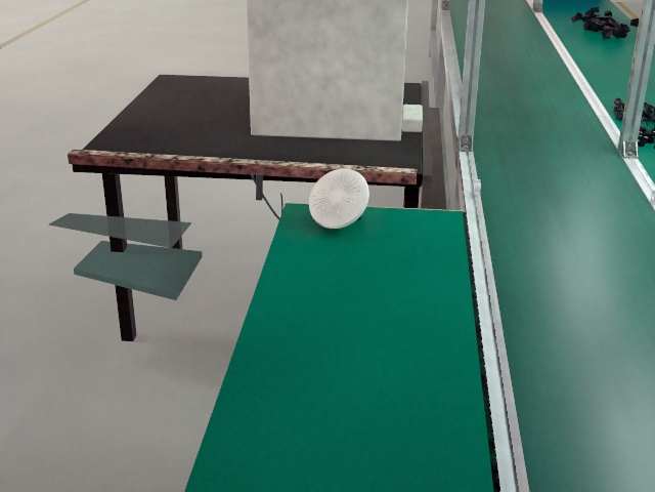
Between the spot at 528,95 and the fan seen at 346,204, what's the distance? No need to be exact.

Roughly 4 feet.

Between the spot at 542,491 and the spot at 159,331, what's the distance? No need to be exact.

Roughly 6 feet.

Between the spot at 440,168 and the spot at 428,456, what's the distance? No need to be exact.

Roughly 5 feet.

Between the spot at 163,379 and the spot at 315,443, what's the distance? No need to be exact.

Roughly 5 feet.

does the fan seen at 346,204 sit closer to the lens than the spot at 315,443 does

No

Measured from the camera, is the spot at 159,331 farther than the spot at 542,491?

Yes

